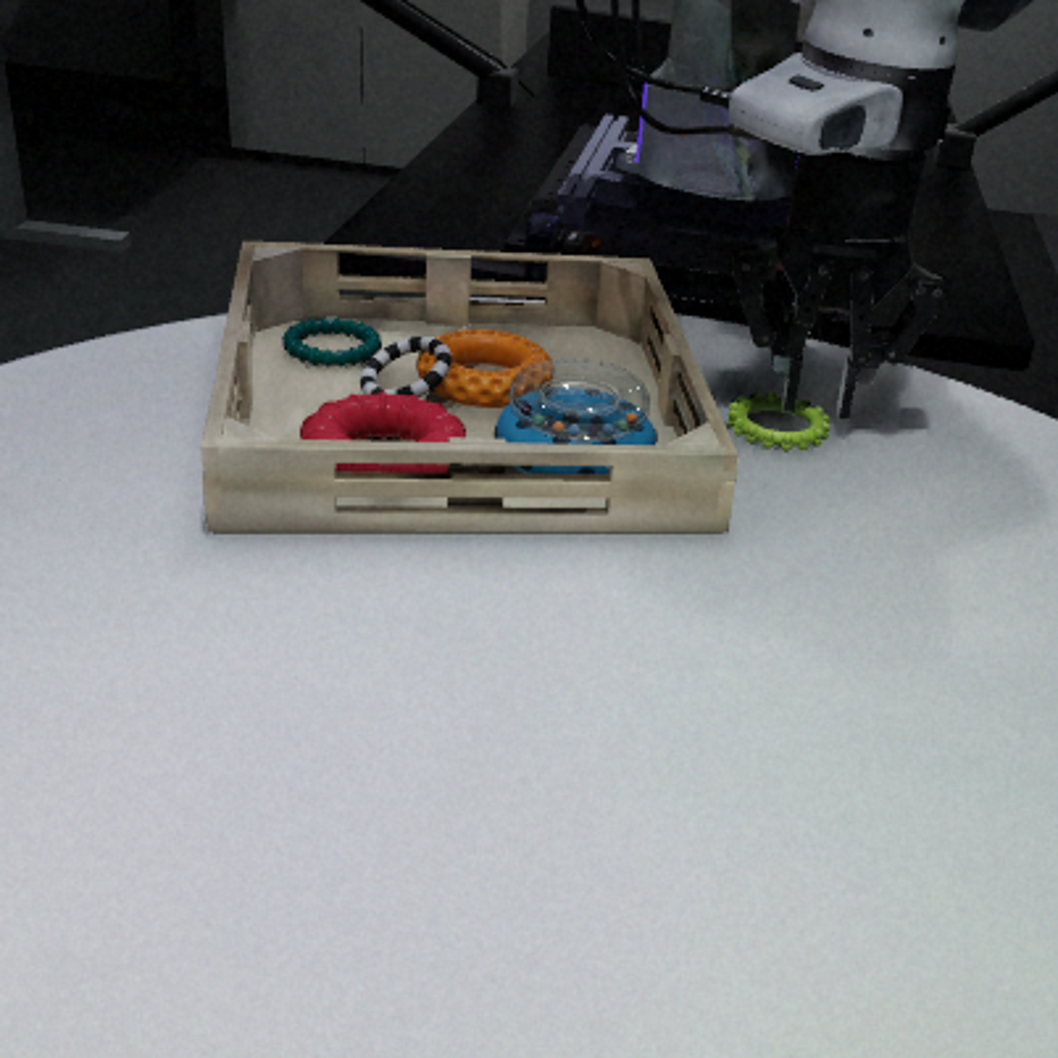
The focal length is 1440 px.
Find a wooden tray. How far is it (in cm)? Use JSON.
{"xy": [261, 438], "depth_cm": 74.2}
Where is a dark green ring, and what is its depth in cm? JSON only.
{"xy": [290, 335], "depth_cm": 94.5}
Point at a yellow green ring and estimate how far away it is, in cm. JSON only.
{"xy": [740, 409], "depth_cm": 94.2}
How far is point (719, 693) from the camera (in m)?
0.693
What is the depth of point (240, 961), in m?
0.520
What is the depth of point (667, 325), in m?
0.938
